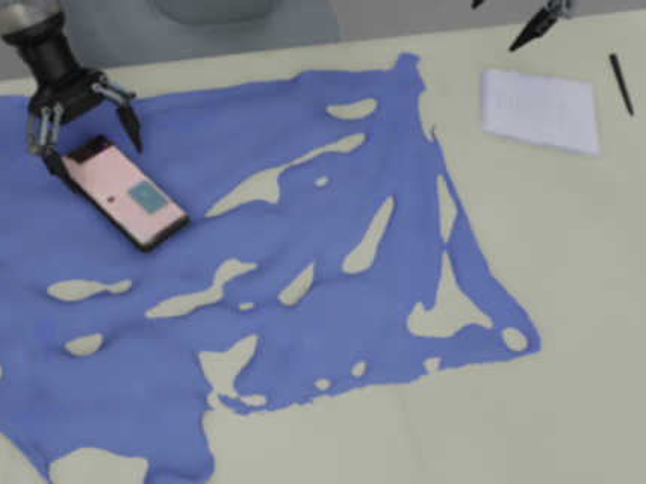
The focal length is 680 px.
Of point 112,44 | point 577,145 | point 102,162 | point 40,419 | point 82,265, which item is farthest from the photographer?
point 112,44

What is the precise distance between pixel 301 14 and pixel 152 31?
0.308m

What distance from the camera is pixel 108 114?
0.878 meters

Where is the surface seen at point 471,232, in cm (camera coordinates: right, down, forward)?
(20.2, -1.3, 93.0)

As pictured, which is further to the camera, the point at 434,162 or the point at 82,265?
the point at 434,162

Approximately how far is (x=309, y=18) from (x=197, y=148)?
610mm

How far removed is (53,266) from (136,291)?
0.097m

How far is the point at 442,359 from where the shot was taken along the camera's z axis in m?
0.835

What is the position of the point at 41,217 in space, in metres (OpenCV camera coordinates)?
(-0.327, -0.029, 0.785)

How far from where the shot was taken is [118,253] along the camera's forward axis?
2.601ft

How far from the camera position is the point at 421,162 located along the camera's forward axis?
3.180ft

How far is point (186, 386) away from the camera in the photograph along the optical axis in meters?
0.734

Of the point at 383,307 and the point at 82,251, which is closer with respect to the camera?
the point at 82,251

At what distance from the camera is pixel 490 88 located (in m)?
1.078

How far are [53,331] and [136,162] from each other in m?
0.240

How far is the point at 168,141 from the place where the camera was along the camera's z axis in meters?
0.881

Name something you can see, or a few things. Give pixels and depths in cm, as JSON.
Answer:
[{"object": "pen", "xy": [614, 58], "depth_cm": 119.7}, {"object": "smartphone", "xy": [145, 206], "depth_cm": 81.2}, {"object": "notebook", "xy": [554, 111], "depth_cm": 109.0}, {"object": "blue cloth", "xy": [29, 242], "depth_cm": 76.5}]

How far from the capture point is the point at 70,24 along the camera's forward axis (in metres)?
1.266
